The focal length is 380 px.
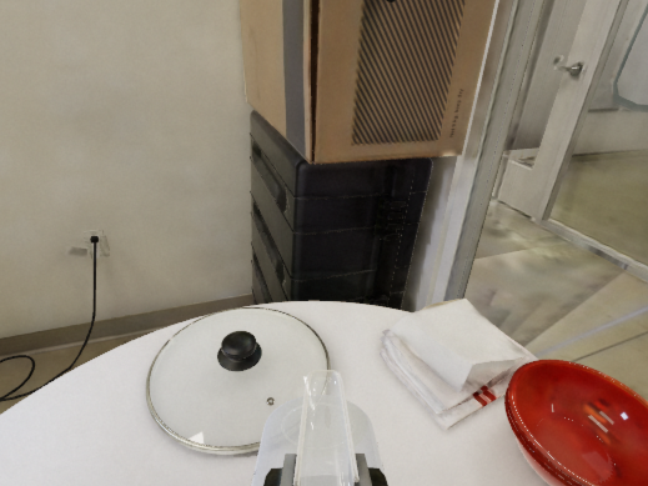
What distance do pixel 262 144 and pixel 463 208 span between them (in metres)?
0.594

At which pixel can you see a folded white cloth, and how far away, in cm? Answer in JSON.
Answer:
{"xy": [453, 354], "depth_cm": 50.7}

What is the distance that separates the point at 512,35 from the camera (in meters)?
0.737

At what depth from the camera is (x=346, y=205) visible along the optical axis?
87.6cm

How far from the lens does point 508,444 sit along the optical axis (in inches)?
17.97

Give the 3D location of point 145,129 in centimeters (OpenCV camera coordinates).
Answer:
(-59.7, -37.9, 124.8)

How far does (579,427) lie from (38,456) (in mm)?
621

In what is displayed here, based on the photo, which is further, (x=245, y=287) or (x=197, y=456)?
(x=245, y=287)

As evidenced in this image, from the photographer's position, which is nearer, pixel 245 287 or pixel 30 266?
pixel 30 266

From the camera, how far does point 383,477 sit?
150 millimetres

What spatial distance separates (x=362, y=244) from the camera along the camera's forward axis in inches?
37.41

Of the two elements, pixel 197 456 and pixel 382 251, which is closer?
pixel 197 456

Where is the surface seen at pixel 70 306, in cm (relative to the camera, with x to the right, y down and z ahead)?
(-98.3, 24.5, 144.7)

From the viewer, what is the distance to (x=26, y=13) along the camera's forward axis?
39.79 inches

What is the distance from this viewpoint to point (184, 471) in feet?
1.342

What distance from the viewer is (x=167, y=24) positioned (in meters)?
1.134

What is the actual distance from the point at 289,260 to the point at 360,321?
361mm

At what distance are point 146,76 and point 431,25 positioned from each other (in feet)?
3.028
